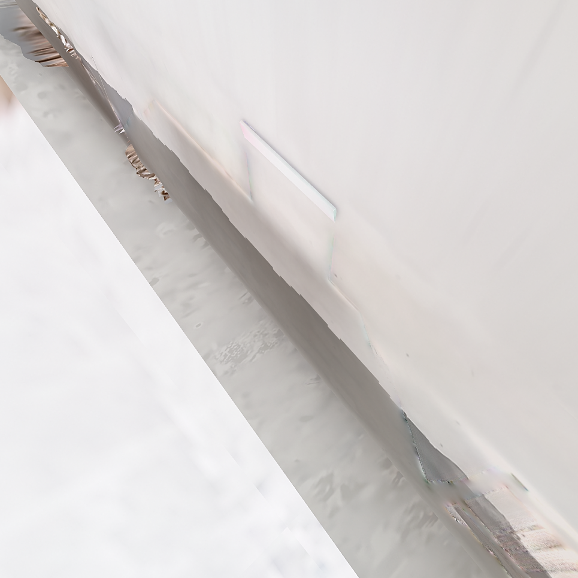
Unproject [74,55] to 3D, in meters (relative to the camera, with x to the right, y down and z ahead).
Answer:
(-0.798, -0.872, 1.579)

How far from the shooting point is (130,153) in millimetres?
1697

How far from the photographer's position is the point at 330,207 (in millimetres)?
659

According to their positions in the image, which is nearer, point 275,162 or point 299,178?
point 299,178

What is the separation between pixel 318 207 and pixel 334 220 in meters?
0.04

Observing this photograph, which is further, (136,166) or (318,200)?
(136,166)

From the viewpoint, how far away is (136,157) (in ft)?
5.62

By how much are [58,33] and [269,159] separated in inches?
55.23

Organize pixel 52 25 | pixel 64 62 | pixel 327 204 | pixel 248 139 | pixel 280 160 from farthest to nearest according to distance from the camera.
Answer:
pixel 64 62, pixel 52 25, pixel 248 139, pixel 280 160, pixel 327 204

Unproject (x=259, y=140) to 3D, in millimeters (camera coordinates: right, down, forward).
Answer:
(-51, -253, 728)

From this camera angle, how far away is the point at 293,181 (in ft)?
2.37

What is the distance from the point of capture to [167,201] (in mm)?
1629

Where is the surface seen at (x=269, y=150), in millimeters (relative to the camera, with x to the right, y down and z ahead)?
(-33, -233, 717)

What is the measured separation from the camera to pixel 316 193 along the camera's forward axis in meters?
0.67

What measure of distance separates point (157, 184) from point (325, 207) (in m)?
1.13

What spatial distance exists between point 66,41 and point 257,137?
1328 millimetres

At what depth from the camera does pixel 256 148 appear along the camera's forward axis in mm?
770

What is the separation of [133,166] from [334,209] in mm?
1313

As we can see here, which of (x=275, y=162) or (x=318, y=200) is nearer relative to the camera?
(x=318, y=200)

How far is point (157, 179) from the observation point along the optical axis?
1.62 meters

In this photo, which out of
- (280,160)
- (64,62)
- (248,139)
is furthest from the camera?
(64,62)

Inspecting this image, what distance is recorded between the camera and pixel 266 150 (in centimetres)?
72.9
